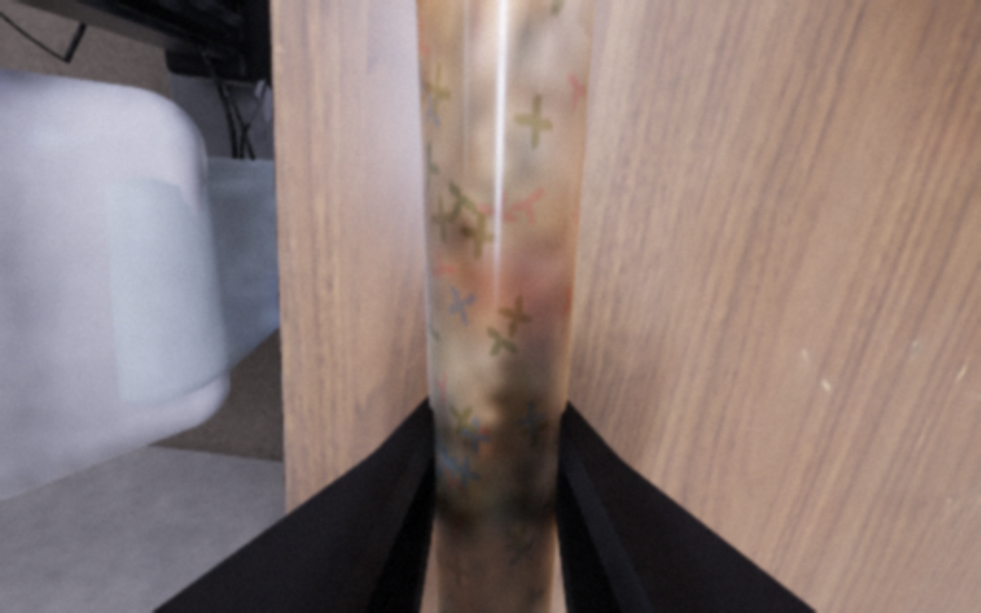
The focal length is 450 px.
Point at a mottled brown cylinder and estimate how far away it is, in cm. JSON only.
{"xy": [504, 414], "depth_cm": 9.1}
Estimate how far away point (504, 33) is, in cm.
7.0
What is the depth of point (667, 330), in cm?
17.9
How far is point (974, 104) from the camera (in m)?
0.151
